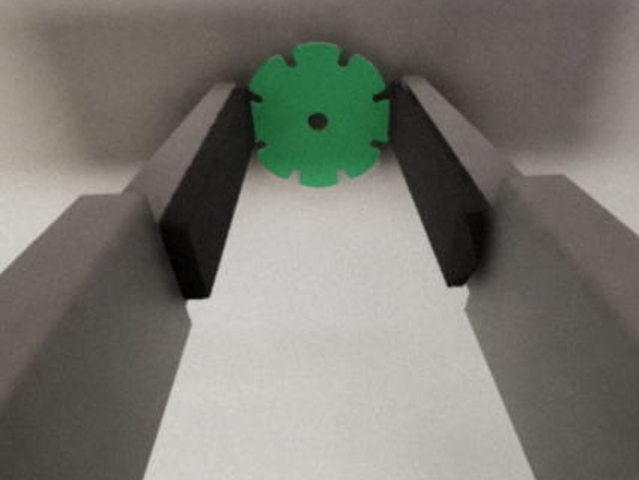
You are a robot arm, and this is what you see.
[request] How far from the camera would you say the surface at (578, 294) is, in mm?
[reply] 27
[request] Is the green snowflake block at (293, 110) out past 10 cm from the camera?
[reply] No
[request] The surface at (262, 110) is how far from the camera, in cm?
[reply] 7.5
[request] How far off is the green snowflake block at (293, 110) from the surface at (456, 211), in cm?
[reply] 4.7
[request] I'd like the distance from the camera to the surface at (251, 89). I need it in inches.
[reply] 2.8
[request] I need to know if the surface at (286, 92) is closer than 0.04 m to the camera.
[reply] No
